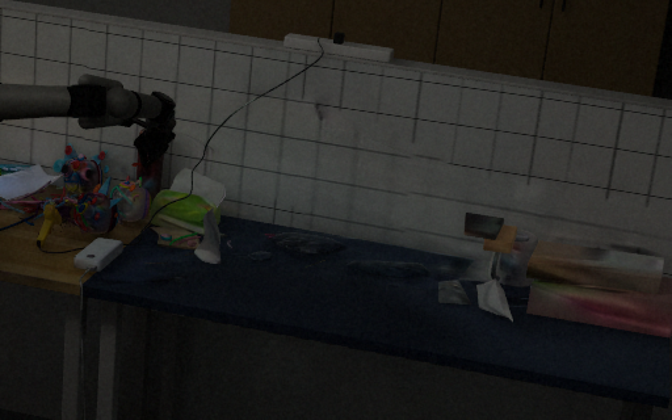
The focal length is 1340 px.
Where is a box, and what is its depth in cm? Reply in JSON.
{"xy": [613, 271], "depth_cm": 314.4}
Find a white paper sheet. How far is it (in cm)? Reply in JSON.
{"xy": [9, 184], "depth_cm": 358.1}
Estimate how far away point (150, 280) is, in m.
3.135
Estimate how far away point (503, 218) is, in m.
3.312
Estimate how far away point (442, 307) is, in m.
3.158
